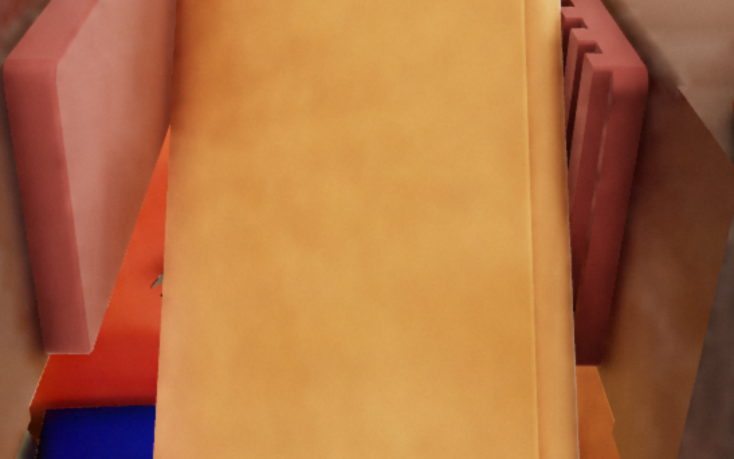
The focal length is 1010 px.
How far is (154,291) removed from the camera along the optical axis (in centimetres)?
37.8

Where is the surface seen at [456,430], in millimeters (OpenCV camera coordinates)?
(6, 13, 66)

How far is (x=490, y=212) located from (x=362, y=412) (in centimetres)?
1.7

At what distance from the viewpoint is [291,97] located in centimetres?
8.3

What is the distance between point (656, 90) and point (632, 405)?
0.73 inches

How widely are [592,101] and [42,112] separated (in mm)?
32

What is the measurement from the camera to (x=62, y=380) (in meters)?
0.432

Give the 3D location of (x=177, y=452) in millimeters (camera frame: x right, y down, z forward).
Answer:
(-17, 19, 89)

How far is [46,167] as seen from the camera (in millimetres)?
60

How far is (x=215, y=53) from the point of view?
9.3cm

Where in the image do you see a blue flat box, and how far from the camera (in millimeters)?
[87,432], 443 millimeters

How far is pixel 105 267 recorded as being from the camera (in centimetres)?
7.1

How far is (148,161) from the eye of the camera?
8.7 centimetres

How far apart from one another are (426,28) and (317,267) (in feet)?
0.065

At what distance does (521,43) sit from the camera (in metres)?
0.066
